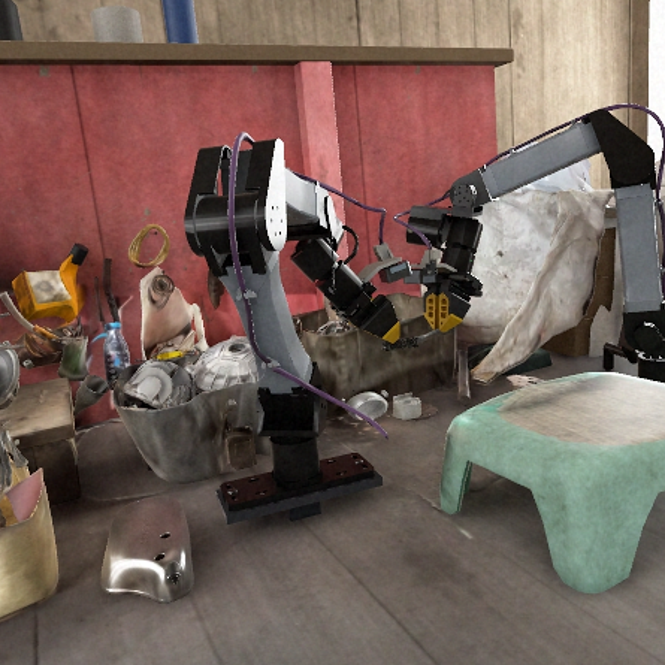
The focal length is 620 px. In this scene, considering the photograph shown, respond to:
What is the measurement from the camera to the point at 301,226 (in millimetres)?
866

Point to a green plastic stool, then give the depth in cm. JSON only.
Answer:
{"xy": [579, 450], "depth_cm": 64.3}

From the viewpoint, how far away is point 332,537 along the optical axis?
0.77 meters

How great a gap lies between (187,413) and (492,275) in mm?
819

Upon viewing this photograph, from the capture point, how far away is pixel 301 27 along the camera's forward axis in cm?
234.2

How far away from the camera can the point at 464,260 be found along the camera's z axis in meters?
1.07

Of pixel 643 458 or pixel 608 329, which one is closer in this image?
pixel 643 458

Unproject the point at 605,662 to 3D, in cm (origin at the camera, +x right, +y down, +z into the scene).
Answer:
(23.3, 28.1, 52.8)

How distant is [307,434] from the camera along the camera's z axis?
789mm

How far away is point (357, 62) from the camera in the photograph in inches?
55.22

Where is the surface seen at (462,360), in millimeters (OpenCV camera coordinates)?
(294, 64, 1408)

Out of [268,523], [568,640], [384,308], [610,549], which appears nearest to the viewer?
[568,640]

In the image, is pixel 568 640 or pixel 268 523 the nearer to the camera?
pixel 568 640

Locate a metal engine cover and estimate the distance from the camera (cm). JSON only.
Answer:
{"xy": [133, 561], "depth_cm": 69.3}

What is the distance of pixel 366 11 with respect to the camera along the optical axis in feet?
8.04

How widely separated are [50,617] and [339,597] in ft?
1.02

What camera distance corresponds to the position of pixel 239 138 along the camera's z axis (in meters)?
0.62

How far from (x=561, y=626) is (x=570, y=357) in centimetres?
94.1

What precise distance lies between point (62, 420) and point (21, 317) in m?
0.33
